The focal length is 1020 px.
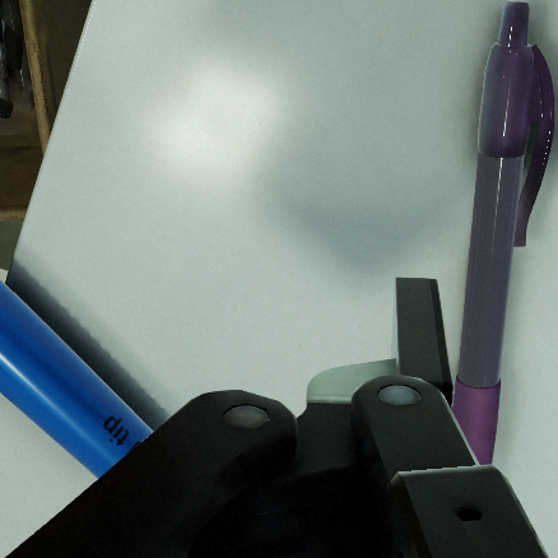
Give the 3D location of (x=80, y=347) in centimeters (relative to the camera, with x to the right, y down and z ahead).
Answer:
(-4.8, 1.7, 25.5)

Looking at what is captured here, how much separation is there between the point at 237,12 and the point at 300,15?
1.3cm

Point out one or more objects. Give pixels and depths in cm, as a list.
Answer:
- purple pen (500,227): 22.8 cm
- blue marker (15,348): 23.4 cm

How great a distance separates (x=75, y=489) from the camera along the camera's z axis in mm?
271

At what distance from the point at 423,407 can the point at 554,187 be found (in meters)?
0.130

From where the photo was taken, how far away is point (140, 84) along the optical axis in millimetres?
229

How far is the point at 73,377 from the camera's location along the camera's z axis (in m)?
0.240

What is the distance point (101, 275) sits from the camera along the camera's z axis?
247mm

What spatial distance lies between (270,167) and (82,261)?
50mm

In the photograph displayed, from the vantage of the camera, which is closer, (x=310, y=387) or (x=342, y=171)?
(x=310, y=387)

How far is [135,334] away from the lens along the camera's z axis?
253 mm

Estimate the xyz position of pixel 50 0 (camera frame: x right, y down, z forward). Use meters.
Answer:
(-0.092, -0.112, 0.429)

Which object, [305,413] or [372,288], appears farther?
[372,288]

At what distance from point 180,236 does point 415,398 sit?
0.129 metres

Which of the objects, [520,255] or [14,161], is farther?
[14,161]

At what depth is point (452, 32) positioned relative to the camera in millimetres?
223

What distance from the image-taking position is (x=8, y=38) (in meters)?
0.489

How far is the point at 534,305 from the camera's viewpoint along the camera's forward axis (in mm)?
247
